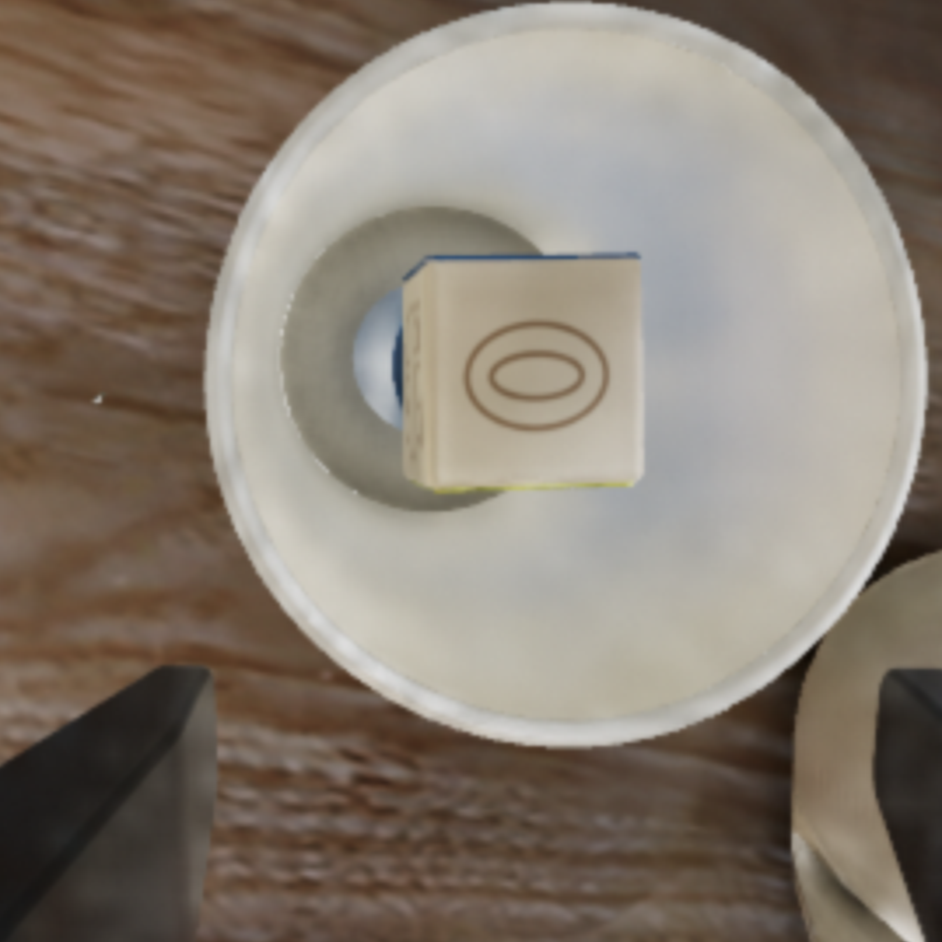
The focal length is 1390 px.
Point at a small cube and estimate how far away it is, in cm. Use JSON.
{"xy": [502, 348], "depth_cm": 18.0}
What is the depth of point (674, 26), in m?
0.166
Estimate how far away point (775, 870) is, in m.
0.286
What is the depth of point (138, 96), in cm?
27.2
